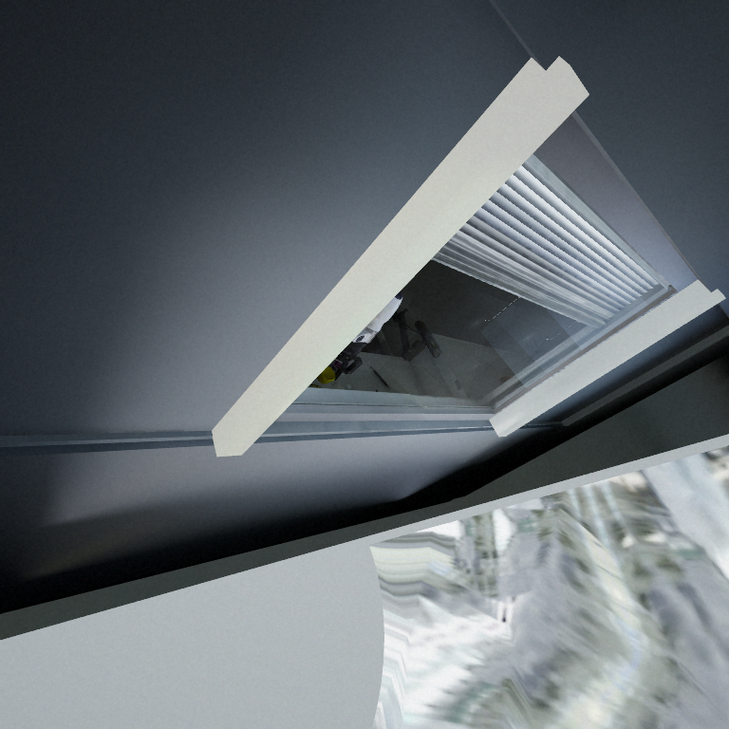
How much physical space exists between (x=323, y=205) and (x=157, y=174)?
0.194 m

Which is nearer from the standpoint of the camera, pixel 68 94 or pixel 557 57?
pixel 68 94

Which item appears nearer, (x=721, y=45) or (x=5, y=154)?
(x=5, y=154)

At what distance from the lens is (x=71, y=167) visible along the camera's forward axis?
409mm

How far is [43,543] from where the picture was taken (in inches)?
42.32

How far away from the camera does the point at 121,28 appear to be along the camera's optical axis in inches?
13.34

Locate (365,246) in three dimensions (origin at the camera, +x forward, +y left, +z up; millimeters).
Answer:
(646, -2, 176)

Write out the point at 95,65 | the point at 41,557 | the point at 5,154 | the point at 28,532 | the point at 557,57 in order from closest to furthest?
1. the point at 95,65
2. the point at 5,154
3. the point at 557,57
4. the point at 28,532
5. the point at 41,557

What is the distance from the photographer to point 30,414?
0.690 metres

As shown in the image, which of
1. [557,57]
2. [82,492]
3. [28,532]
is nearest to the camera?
[557,57]

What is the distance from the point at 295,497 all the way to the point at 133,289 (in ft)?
3.880

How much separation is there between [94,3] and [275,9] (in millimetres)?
136

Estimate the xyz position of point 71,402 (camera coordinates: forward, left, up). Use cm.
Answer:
(70.3, 47.5, -6.2)

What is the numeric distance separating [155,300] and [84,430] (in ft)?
1.187

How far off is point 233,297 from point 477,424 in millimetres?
1346

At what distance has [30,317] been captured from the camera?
53.5cm

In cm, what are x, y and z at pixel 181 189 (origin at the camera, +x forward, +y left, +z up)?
(46.7, 19.7, 18.9)

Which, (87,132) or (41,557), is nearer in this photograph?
(87,132)

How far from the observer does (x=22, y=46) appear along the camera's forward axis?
326 mm

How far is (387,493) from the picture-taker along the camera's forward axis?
214.2 centimetres

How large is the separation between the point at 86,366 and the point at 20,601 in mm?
1301

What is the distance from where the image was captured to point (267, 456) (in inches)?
44.56

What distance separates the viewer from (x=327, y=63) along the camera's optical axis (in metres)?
0.414
